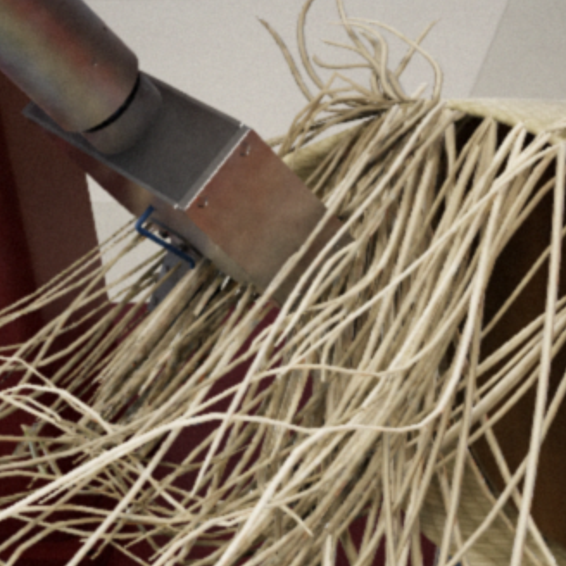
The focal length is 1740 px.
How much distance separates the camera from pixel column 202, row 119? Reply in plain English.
Estimated at 716 mm.
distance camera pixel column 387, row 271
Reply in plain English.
The camera is 752 mm from pixel column 387, row 271.
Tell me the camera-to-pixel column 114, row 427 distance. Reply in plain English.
Pixel column 114, row 427 sits about 778 mm away.
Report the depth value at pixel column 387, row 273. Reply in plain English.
Around 752 mm.
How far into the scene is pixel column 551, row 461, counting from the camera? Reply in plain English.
I'd estimate 835 mm.
